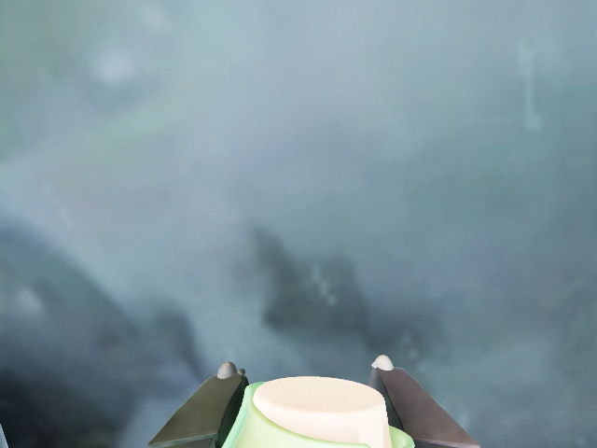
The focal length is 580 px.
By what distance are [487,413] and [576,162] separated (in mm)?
85

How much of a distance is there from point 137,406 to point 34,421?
3.3 centimetres

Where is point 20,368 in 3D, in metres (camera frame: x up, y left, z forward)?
(-0.042, 0.081, 0.169)

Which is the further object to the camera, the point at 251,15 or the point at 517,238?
the point at 517,238

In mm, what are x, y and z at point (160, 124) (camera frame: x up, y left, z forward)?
(23, 32, 132)

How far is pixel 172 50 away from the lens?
124 millimetres

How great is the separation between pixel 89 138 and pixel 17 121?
16 millimetres

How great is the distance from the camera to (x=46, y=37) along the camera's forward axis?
123 mm

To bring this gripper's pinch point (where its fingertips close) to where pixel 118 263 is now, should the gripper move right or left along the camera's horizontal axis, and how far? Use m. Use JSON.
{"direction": "left", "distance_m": 0.049}

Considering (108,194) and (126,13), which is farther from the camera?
(108,194)

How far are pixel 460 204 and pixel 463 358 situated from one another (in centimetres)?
5.1

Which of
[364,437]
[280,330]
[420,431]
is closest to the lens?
[364,437]

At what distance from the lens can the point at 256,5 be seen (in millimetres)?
120

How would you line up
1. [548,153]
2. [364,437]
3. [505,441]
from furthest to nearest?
[505,441], [548,153], [364,437]

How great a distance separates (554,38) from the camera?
124mm

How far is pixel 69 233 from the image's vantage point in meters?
0.147

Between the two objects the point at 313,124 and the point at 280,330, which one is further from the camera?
the point at 280,330

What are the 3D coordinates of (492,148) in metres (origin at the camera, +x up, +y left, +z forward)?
(0.018, -0.046, 0.136)

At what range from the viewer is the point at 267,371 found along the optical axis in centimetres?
17.0

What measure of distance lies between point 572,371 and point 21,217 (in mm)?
159

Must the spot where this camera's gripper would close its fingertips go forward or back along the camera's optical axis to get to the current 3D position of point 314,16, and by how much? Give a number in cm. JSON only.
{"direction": "back", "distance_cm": 2.5}

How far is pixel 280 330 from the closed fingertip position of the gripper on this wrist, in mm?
20

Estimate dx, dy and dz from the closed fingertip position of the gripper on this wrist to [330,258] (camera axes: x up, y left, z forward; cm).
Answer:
(3.0, -0.6, 0.5)

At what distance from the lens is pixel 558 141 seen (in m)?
0.135

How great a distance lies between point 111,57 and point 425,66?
0.068 meters

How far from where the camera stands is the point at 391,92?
0.424 ft

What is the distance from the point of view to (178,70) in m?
0.126
